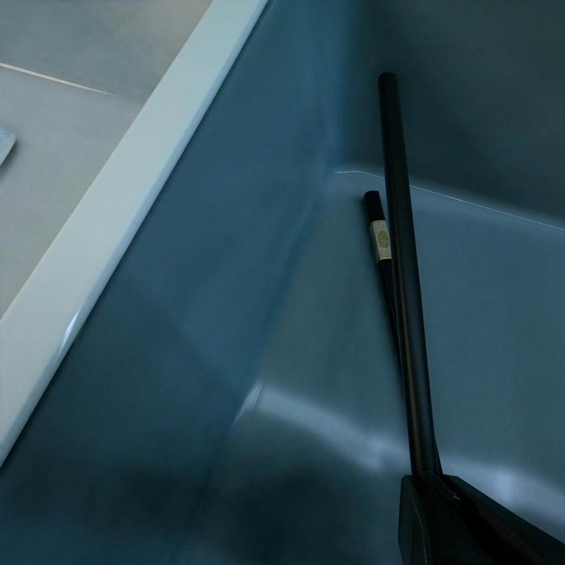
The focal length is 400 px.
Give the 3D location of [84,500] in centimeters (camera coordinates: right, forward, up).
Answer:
(-4.4, 8.8, -4.9)

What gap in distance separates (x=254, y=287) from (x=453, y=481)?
8.7 centimetres

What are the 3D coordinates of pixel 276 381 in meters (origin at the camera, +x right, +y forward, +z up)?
(-0.003, 0.159, -0.040)

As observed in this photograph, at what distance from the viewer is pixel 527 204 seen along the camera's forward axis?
0.615 ft

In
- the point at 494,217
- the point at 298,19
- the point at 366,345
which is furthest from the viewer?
the point at 494,217

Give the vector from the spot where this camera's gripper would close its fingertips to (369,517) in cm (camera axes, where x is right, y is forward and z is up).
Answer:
(-0.9, 3.3, -2.2)

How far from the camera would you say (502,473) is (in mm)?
146

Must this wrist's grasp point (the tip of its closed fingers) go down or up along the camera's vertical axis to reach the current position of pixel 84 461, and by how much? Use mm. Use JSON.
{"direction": "up", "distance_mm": 22}

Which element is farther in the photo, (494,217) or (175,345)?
(494,217)

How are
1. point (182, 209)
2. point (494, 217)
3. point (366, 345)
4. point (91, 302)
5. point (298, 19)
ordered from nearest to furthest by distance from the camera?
1. point (91, 302)
2. point (182, 209)
3. point (298, 19)
4. point (366, 345)
5. point (494, 217)

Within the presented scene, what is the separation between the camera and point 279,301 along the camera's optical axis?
171mm

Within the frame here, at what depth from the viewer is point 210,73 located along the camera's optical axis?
10.0 cm

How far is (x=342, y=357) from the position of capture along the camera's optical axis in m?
0.163

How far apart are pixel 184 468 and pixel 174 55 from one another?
7.25 inches

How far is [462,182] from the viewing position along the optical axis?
0.623 feet

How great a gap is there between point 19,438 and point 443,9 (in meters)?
0.180

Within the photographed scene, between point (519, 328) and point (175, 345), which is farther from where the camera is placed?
point (519, 328)

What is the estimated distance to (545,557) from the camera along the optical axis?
71 millimetres

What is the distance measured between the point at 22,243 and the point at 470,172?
0.696 ft

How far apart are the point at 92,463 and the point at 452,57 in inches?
7.05

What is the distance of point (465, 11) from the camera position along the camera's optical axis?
14.1 centimetres

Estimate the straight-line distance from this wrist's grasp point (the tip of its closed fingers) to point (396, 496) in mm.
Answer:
39

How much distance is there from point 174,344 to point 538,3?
6.38 inches

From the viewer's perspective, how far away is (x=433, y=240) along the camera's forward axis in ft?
0.609

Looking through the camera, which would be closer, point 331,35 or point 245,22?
point 245,22

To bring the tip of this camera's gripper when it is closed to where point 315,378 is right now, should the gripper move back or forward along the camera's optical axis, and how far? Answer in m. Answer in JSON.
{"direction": "forward", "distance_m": 0.052}

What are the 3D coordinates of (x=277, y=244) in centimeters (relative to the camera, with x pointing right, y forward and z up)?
(-0.2, 15.9, 1.5)
